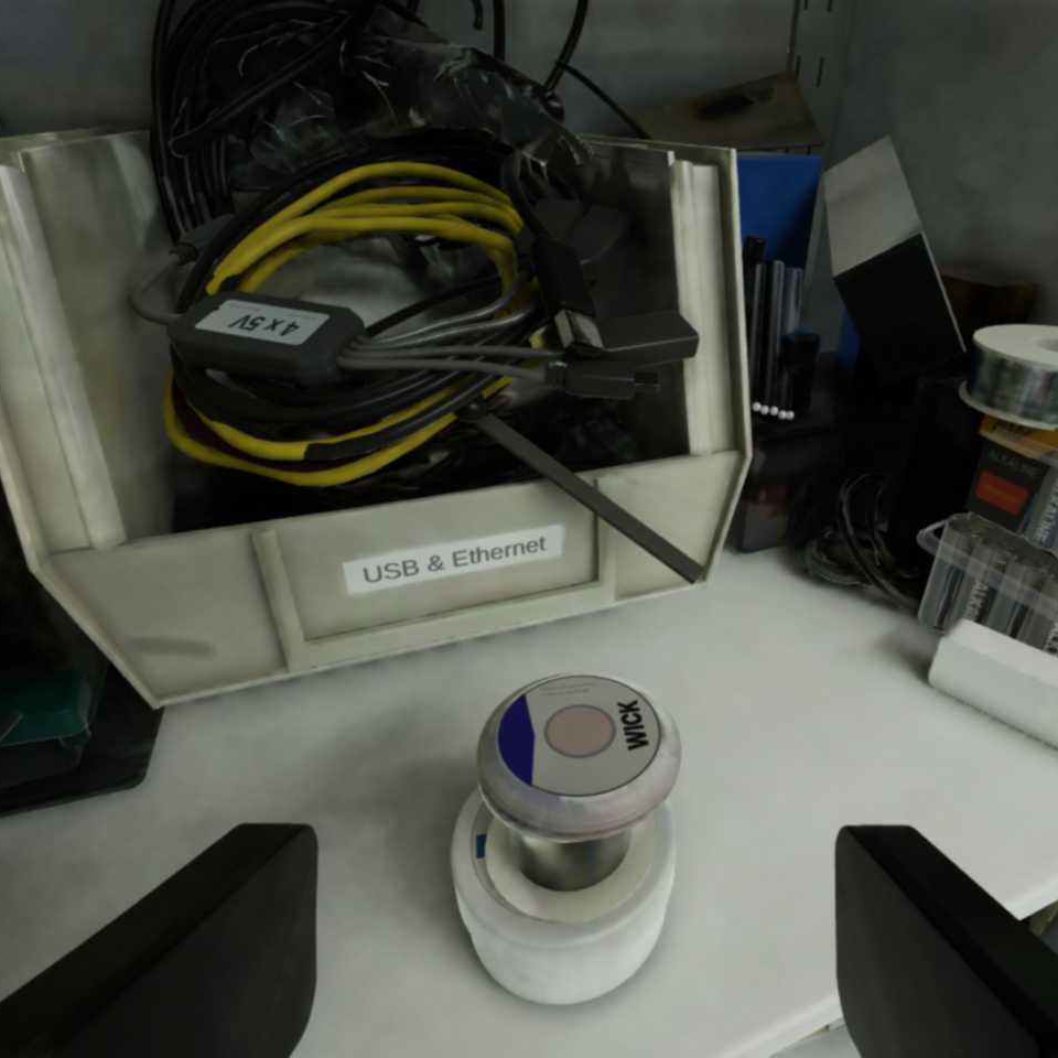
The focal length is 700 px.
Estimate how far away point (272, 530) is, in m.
0.195
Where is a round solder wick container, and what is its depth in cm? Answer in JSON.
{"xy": [574, 725], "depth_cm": 15.2}
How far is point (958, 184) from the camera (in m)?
0.403
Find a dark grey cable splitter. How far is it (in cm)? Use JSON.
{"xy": [308, 346], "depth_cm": 19.9}
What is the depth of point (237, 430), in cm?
20.0
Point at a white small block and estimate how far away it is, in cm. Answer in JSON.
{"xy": [1008, 670], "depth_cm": 24.6}
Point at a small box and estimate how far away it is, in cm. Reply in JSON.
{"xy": [893, 238], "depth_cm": 29.8}
